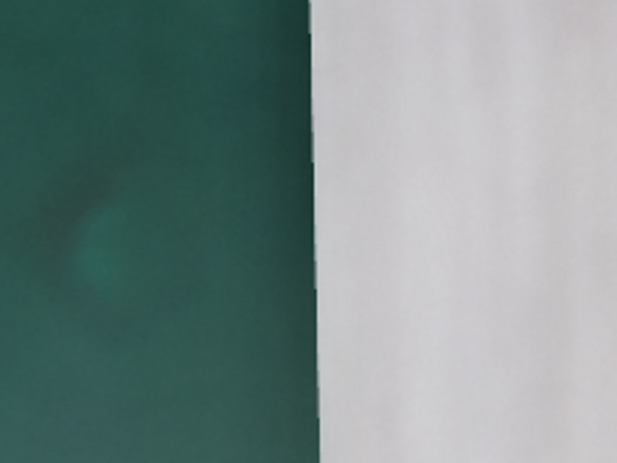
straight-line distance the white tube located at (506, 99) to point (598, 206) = 1.0 cm
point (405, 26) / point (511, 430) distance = 2.9 cm
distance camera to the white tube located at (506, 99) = 12.8 cm
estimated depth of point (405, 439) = 13.3 cm
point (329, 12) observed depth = 14.1 cm
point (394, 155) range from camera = 13.3 cm
